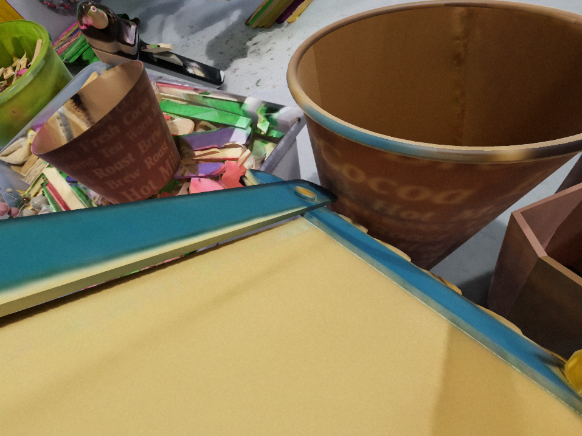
- Please give distance of the spot at pixel x=179, y=421 from the black hot glue gun seen at x=117, y=35.
[A] 68.3 centimetres
[B] 26.4 centimetres
[C] 42.4 centimetres
- [B] 26.4 centimetres
- which one closer to camera, the spot at pixel x=211, y=394 or the black hot glue gun seen at x=117, y=35?
[A] the black hot glue gun seen at x=117, y=35
[B] the spot at pixel x=211, y=394
- [B] the spot at pixel x=211, y=394
- Is the small brown paper cup seen at x=115, y=126 less than 20 centimetres away from where the picture was taken?
[A] No
[B] Yes
- [B] Yes
- What's the distance from my viewpoint to the beaded string seen at x=0, y=206?
[A] 9.3 centimetres
[B] 15.2 centimetres
- [B] 15.2 centimetres
- Given the spot at pixel x=410, y=33 and the spot at pixel x=332, y=133, return the one closer to the camera.
[A] the spot at pixel x=332, y=133
[B] the spot at pixel x=410, y=33
- [A] the spot at pixel x=332, y=133
- Range to the spot at pixel x=129, y=196?
[A] 25.8 centimetres
[B] 15.3 centimetres
[C] 9.1 centimetres
[D] 43.6 centimetres
- [B] 15.3 centimetres
- Is it the spot at pixel x=61, y=65 or the spot at pixel x=46, y=208 that's closer to the camera?
[A] the spot at pixel x=46, y=208
[B] the spot at pixel x=61, y=65
- [A] the spot at pixel x=46, y=208
- Where along the depth axis is the spot at pixel x=179, y=421, counting from the camera?
[A] 4.2 centimetres
[B] 2.8 centimetres
- [B] 2.8 centimetres
